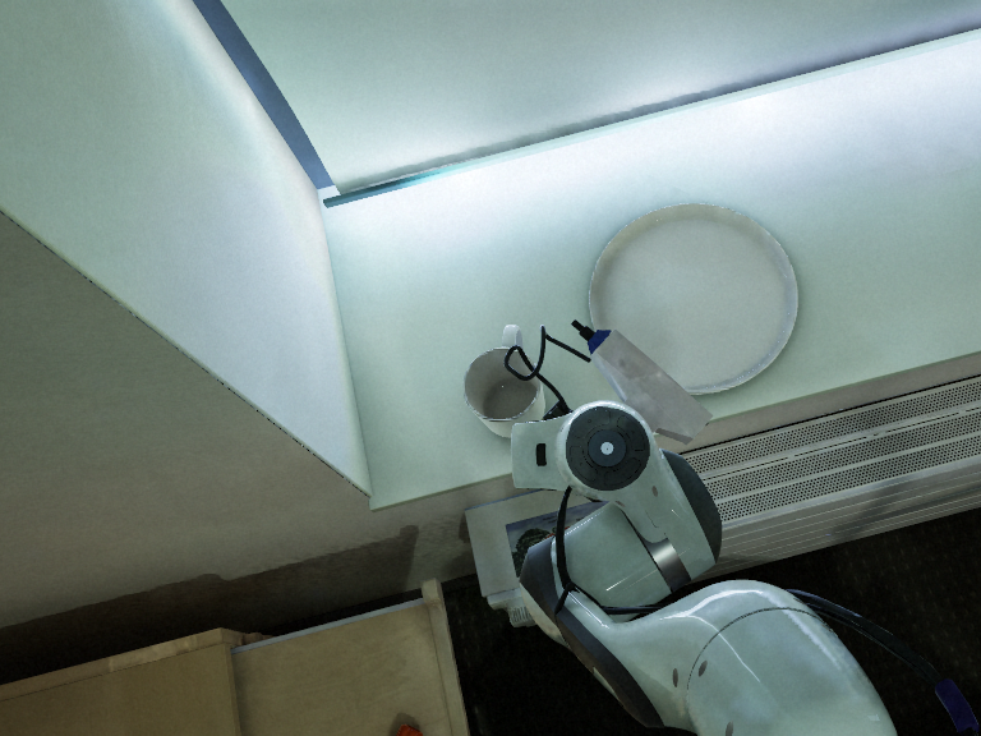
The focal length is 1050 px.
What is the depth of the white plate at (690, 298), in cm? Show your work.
Physical span ≈ 26.3 cm
Edges: (614, 236), (782, 347)
Span in the image = √((782 - 614)² + (347 - 236)²) = 201 px
Depth = focal length · physical span / span in the image = 1050 · 26.3 / 201 = 137.4 cm
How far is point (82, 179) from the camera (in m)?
0.70
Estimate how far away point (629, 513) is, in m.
0.86
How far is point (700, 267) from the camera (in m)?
1.36
